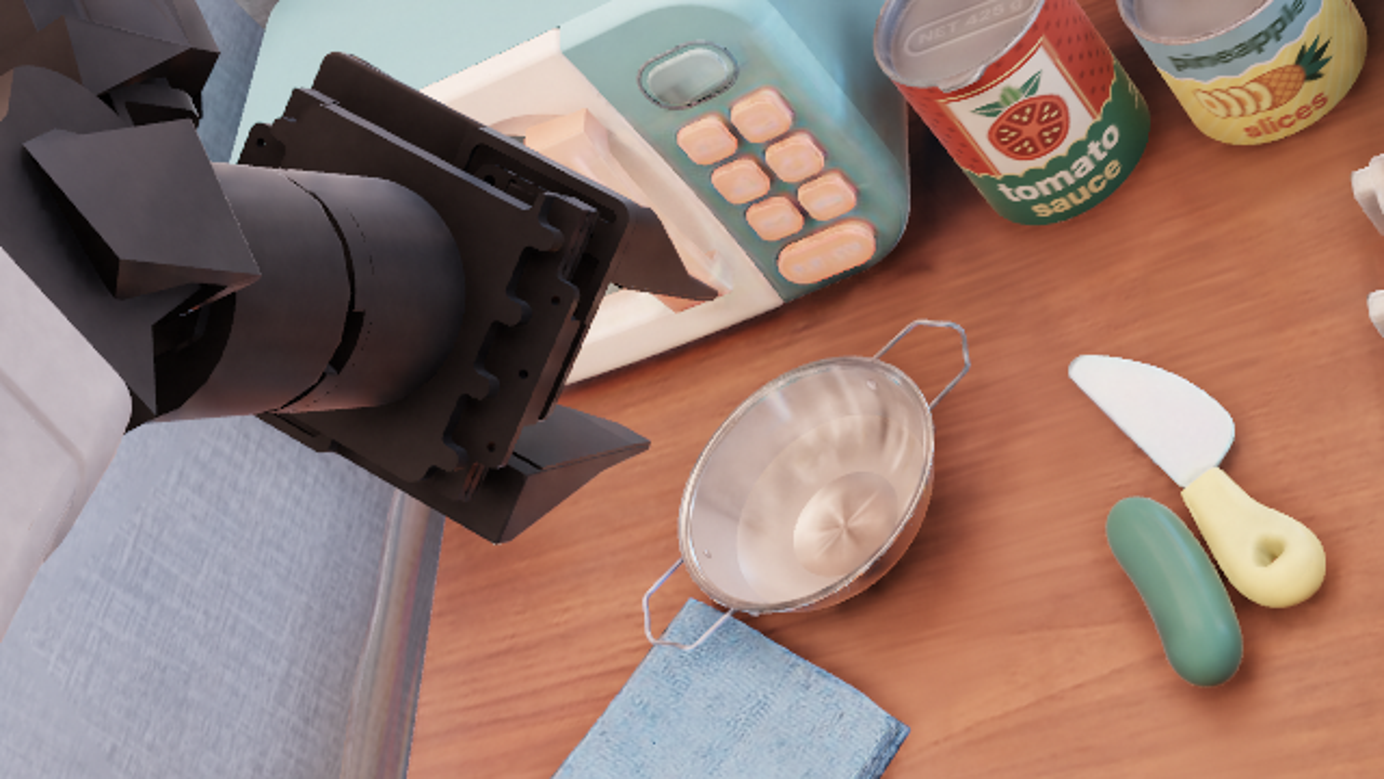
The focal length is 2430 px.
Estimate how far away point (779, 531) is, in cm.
83.5
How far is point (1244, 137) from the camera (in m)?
0.811
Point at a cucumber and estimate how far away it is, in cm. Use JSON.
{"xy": [1175, 591], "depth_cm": 70.5}
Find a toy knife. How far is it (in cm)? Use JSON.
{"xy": [1149, 397], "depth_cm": 77.5}
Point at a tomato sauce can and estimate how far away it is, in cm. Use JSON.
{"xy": [1101, 109], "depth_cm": 81.9}
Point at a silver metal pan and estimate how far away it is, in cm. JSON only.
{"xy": [850, 492], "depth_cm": 82.9}
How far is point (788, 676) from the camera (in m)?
0.789
